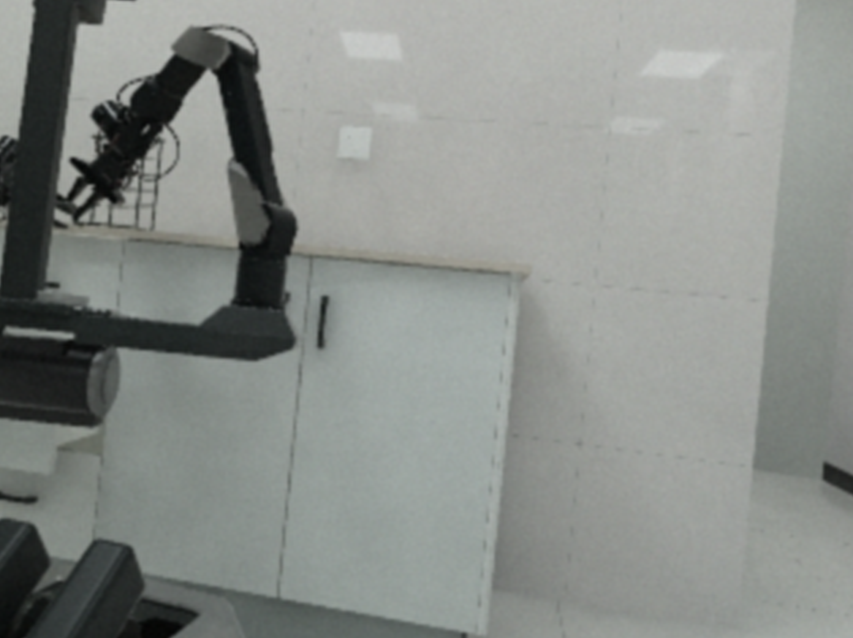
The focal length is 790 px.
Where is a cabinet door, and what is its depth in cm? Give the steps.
Pixel: (416, 403)
Edge pixels: (377, 616), (412, 266)
Span in pixels = sqrt((412 - 377)^2 + (616 - 266)^2) = 352 px
Actual span ≈ 66.4 cm
Distance = focal length * actual span / span in pixels = 790 * 66.4 / 352 = 149.0 cm
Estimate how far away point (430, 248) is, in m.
2.068
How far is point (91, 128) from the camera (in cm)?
227.4
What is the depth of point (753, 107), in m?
1.923
